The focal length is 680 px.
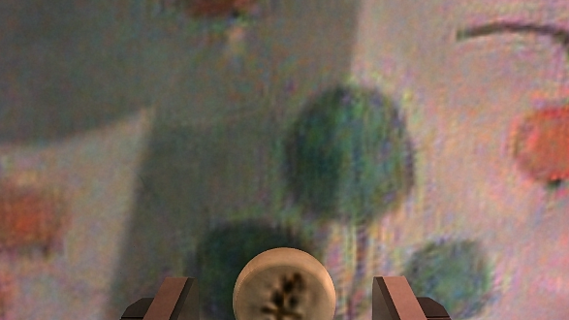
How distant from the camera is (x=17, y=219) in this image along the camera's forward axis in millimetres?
166

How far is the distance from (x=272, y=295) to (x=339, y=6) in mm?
69

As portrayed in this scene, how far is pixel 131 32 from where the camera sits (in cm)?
15.7

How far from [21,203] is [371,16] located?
0.314 feet

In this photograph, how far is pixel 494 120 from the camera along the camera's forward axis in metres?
0.161

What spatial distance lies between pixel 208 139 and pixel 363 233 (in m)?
0.044

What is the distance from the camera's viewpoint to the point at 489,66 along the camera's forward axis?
15.8 centimetres

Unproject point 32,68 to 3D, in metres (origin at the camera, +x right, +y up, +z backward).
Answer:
(-0.059, 0.022, -0.159)

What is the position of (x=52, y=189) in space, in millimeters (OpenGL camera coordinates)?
(-57, -7, -165)

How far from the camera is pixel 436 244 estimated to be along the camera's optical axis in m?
0.167

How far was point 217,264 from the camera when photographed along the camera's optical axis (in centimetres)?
16.8

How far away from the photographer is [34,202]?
0.165 meters

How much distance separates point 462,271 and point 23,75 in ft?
0.382

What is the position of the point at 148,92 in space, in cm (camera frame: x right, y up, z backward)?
(-3.2, 1.6, -15.9)

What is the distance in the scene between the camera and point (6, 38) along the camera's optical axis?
158 millimetres

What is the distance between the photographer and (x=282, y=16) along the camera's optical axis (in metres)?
0.157

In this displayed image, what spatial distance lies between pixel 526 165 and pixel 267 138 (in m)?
0.063

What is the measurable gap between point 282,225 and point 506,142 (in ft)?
0.188
